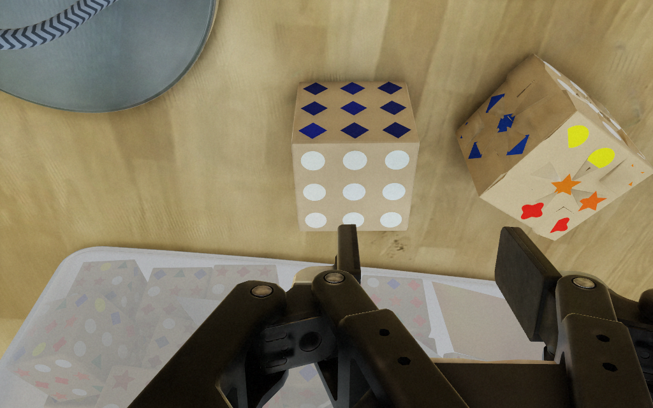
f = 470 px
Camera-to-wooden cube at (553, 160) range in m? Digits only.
0.21
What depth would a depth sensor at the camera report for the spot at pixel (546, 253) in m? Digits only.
0.33
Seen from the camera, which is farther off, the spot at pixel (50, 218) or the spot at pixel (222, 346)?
spot at pixel (50, 218)
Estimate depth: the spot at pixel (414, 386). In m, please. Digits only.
0.08
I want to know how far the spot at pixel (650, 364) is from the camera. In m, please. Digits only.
0.12
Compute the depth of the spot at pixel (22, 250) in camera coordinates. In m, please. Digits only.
0.34
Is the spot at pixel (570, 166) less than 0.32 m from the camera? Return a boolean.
true
